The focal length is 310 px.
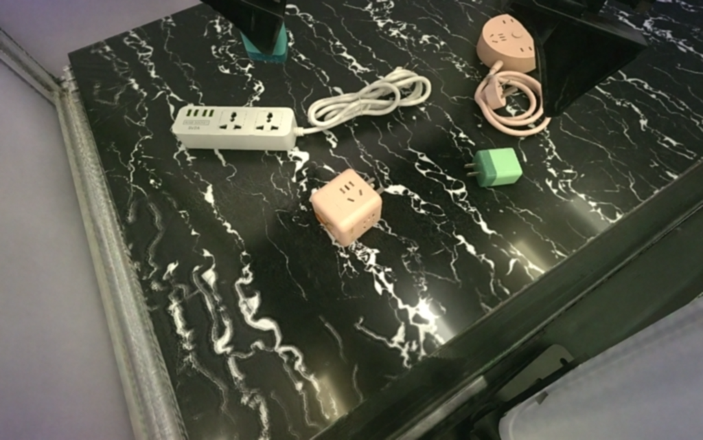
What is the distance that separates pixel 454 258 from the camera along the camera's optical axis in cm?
35.4

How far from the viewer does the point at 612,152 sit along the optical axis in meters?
0.407

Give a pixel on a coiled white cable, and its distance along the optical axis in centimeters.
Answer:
(395, 78), 41.9 centimeters

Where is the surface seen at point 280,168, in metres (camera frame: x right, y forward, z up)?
(-0.095, 0.415, 0.068)

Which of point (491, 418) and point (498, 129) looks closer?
point (491, 418)

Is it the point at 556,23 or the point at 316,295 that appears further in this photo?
the point at 316,295

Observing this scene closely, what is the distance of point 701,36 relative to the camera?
49.3 centimetres

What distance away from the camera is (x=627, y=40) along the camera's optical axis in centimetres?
20.6

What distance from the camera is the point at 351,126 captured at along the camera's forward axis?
17.38 inches

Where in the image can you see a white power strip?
(212, 125)

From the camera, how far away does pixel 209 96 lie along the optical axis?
1.566 ft

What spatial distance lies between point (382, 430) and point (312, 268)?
173 mm

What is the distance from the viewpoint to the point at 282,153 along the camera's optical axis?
0.426 metres

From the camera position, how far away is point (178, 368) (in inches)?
12.42

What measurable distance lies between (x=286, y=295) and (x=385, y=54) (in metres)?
0.405

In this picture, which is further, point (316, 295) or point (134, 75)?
point (134, 75)

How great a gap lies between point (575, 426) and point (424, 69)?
19.31 inches

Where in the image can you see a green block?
(489, 163)

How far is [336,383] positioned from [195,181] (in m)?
0.305

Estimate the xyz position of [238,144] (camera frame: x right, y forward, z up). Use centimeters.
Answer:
(-15.3, 42.1, 10.2)

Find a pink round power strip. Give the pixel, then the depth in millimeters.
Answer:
(508, 38), 464 millimeters
